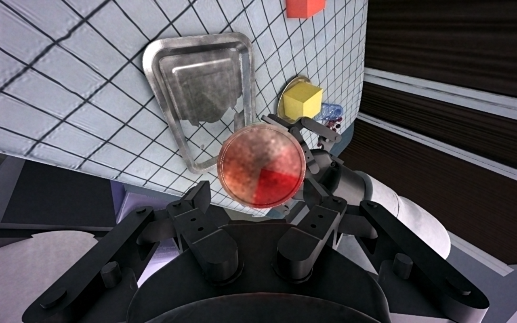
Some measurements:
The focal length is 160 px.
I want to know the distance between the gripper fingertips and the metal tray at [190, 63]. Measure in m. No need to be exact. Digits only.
0.23
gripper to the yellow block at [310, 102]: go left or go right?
right
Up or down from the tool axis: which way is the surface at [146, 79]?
up
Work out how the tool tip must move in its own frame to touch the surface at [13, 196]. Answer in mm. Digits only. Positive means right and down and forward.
[-386, 59, 94]
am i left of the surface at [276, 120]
yes
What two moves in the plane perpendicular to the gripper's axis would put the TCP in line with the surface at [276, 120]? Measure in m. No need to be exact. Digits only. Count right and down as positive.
[0.03, -0.06]
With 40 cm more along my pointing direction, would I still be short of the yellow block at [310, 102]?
no
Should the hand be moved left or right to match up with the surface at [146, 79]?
left
